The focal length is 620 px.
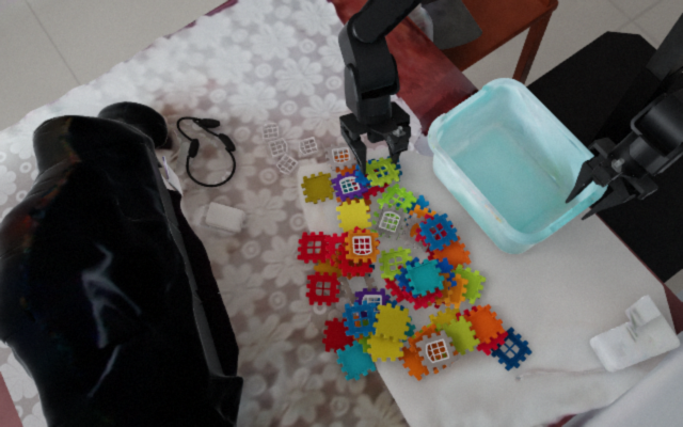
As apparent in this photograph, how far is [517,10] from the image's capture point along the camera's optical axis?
5.074 ft

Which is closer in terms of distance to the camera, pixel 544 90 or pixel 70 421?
pixel 70 421

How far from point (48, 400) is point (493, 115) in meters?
0.820

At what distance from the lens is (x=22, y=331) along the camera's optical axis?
781 millimetres

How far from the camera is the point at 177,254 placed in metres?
0.853

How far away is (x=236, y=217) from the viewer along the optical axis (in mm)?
1064

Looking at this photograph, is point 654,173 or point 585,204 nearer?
point 654,173

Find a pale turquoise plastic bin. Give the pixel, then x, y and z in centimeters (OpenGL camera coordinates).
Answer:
(518,187), at (30.5, 4.5, -106.5)

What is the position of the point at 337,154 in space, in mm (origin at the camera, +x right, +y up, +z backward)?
(-7, 106, -1097)

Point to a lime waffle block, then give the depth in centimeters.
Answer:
(390, 176), 105.6 centimeters

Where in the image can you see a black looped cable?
(201, 123)

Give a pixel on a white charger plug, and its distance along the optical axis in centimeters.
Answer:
[217, 210], 107.1 centimeters

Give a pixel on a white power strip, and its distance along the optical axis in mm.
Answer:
[615, 342], 936 mm

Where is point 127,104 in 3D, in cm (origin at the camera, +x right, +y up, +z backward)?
(-37.9, 19.4, -109.1)

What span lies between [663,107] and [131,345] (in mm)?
752

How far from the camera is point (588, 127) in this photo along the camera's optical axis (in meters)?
1.623

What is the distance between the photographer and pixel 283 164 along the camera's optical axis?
110.4 cm

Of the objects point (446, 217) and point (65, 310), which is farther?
point (446, 217)

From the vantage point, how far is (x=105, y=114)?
108.4 centimetres

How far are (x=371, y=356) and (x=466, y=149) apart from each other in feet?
1.323

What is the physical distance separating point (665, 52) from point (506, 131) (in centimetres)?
39.7

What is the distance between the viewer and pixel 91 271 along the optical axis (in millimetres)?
818

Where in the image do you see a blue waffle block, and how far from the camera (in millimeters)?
(433,241), 1016 millimeters
